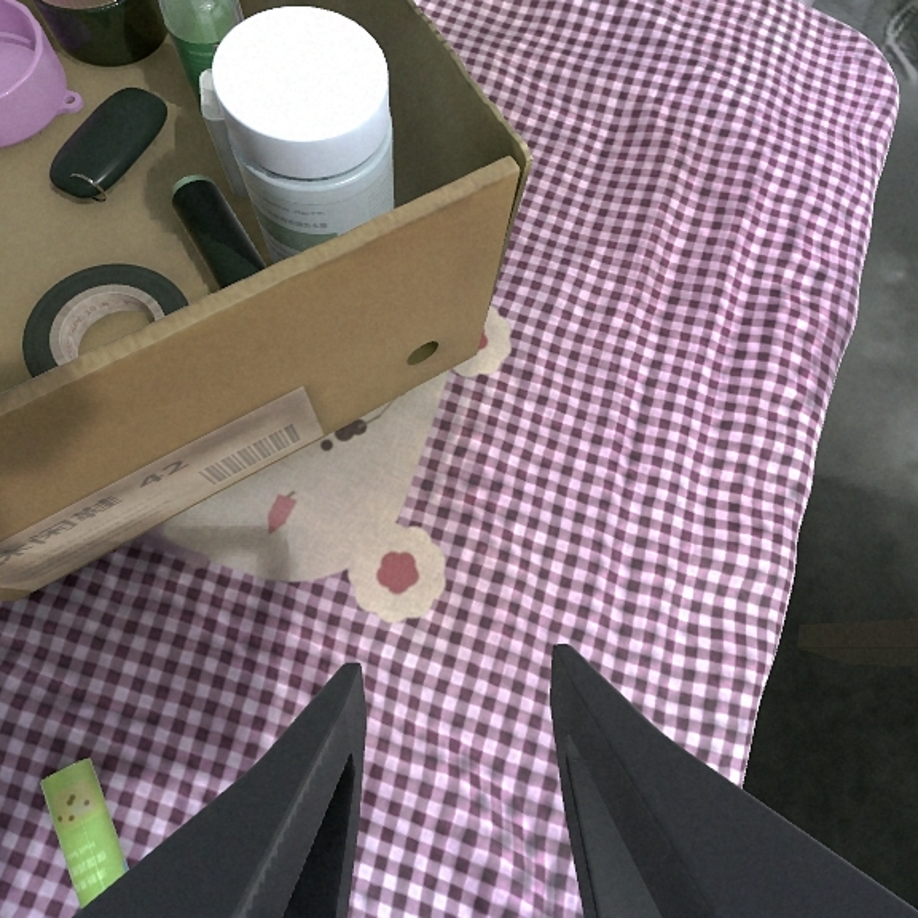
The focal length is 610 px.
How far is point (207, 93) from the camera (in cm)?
23.7
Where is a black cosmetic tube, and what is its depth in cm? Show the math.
Pixel: (193, 201)
Edges: (175, 212), (219, 190)
Apparent size = √((219 − 175)² + (212 − 190)²) = 49 px
True size ≈ 2.0 cm
Depth = focal length × true size ÷ apparent size = 610 × 2.0 ÷ 49 = 24.9 cm
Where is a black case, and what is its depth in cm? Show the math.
Pixel: (99, 142)
Edges: (67, 192), (150, 92)
Apparent size = √((150 − 67)² + (192 − 92)²) = 130 px
True size ≈ 5.9 cm
Depth = focal length × true size ÷ apparent size = 610 × 5.9 ÷ 130 = 27.7 cm
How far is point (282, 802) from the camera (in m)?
0.067
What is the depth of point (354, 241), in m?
0.149
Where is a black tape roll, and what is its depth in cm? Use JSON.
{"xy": [64, 335], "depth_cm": 23.8}
